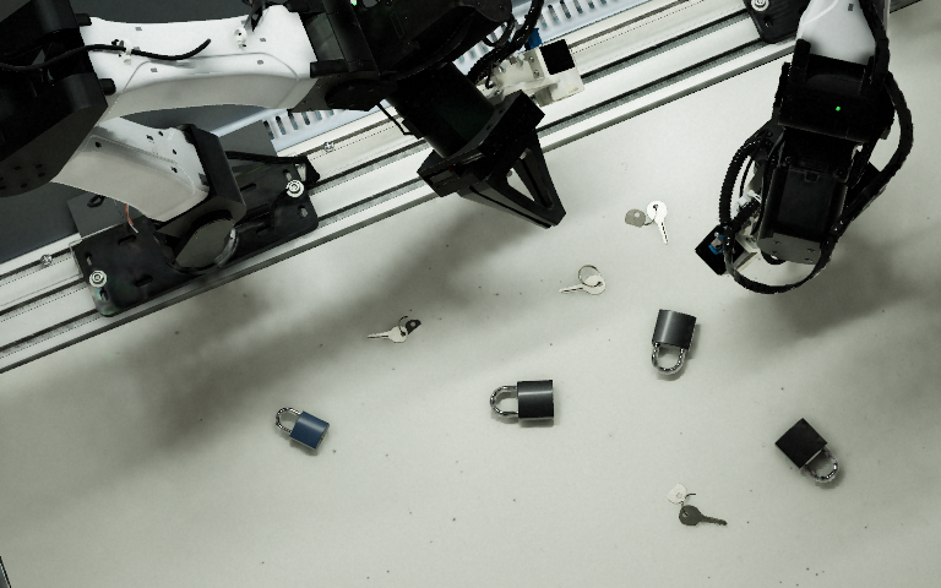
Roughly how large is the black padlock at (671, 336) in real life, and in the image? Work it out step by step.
True size ≈ 5.2 cm
Endpoints: (663, 373), (678, 312)
Size in the image = √((678 − 663)² + (373 − 312)²) = 63 px
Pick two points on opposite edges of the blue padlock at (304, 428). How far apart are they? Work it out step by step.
True size ≈ 4.4 cm
Endpoints: (276, 414), (323, 437)
Size in the image = √((323 − 276)² + (437 − 414)²) = 52 px
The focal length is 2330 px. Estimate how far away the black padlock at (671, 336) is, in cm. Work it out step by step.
Distance from the camera = focal length × true size / size in the image = 2330 × 5.2 / 63 = 192.3 cm
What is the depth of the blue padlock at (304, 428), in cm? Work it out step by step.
Distance from the camera = focal length × true size / size in the image = 2330 × 4.4 / 52 = 197.2 cm
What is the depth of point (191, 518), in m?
1.890
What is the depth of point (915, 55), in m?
1.972
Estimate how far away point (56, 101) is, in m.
1.553
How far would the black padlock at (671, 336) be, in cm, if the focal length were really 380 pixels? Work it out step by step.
Distance from the camera = focal length × true size / size in the image = 380 × 5.2 / 63 = 31.4 cm
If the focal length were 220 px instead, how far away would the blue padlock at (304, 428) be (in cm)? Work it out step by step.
Distance from the camera = focal length × true size / size in the image = 220 × 4.4 / 52 = 18.6 cm
